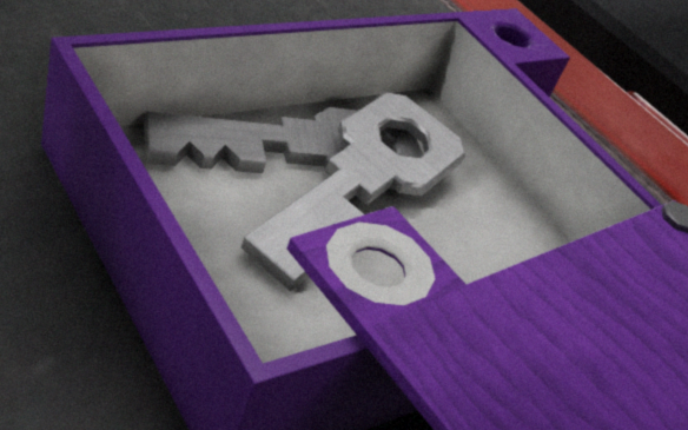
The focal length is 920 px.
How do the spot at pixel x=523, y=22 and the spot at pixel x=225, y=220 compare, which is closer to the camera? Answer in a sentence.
I'd say the spot at pixel x=225, y=220.
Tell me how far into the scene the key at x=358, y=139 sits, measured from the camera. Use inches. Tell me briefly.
About 8.4 in from the camera.
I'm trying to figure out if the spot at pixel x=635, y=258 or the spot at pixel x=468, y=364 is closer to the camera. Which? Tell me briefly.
Going with the spot at pixel x=468, y=364.
